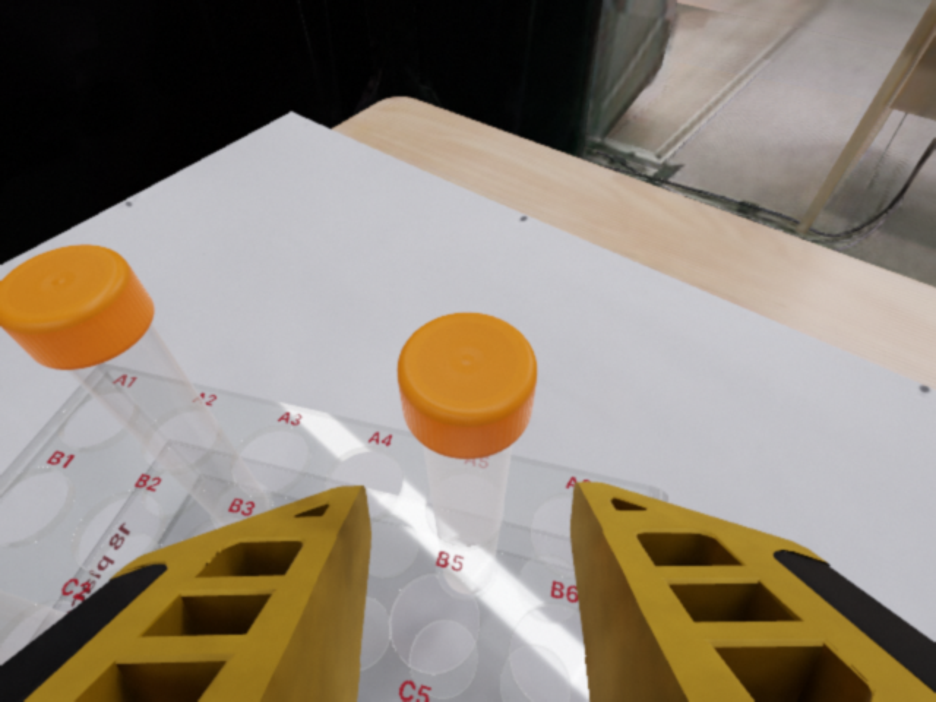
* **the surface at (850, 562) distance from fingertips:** 0.16m
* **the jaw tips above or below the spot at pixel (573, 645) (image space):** above
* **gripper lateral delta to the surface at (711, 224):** 0.15m right
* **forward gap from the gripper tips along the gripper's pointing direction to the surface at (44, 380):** 0.12m
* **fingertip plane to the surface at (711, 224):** 0.25m
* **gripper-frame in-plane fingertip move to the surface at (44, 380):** 0.19m left, then 0.05m down
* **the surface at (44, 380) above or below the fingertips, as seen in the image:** above
